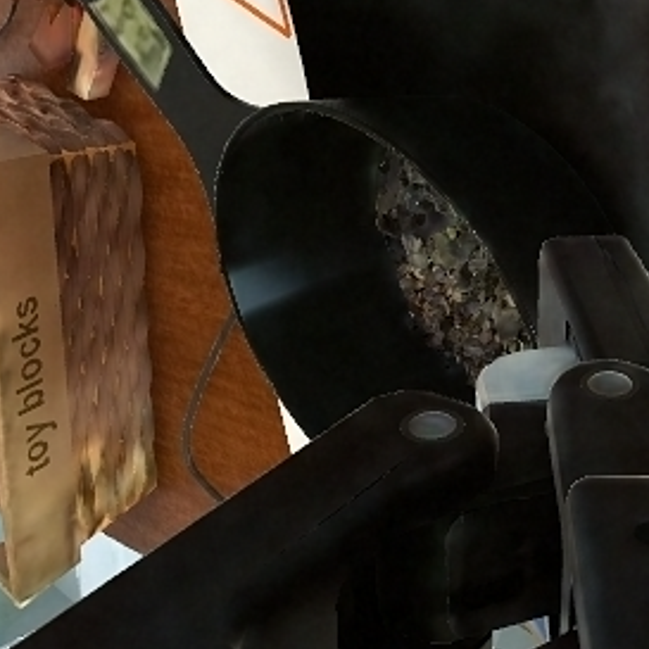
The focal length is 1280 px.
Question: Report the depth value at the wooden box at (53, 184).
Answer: It's roughly 73.5 centimetres from the lens.

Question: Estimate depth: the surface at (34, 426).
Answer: The surface at (34, 426) sits about 78.8 centimetres away.

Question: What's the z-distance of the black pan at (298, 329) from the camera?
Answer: It's roughly 27.9 centimetres from the lens.

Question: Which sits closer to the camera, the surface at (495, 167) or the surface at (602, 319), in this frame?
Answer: The closer one is the surface at (602, 319).

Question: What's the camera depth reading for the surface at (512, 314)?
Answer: 24.6 centimetres.

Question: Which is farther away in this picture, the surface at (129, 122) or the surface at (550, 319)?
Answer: The surface at (129, 122) lies farther out.

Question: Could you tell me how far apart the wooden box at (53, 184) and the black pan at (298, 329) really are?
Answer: It comes to 48.6 centimetres.

